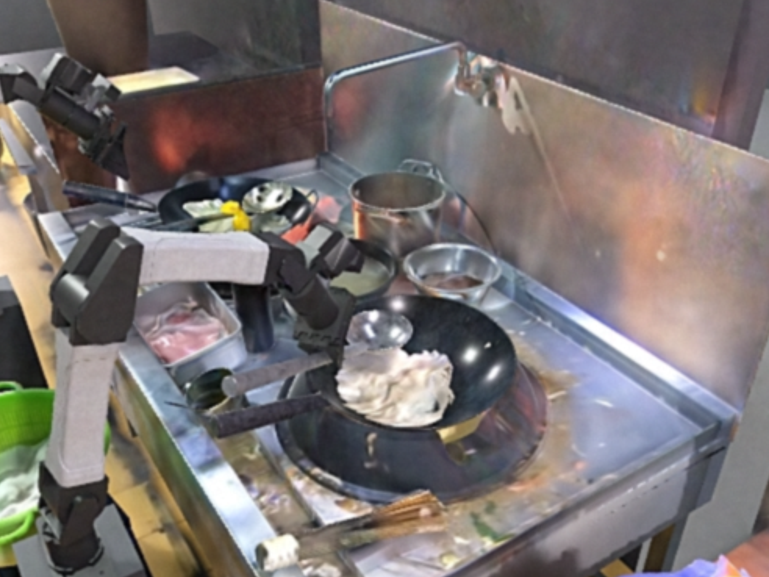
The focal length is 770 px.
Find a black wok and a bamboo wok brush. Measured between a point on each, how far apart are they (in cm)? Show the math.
Black wok: pixel (430, 324), depth ≈ 150.3 cm
Bamboo wok brush: pixel (311, 543), depth ≈ 106.9 cm
Difference in the image plane ≈ 36.7 cm
Depth difference = 150.3 − 106.9 = 43.4 cm
Distance = √(difference in the image plane² + depth difference²) = √(36.7² + 43.4²) = 56.8 cm
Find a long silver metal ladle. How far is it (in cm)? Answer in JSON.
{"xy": [385, 330], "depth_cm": 143.7}
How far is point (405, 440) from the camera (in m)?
1.220
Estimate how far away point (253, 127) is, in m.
2.213
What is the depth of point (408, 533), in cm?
114.2
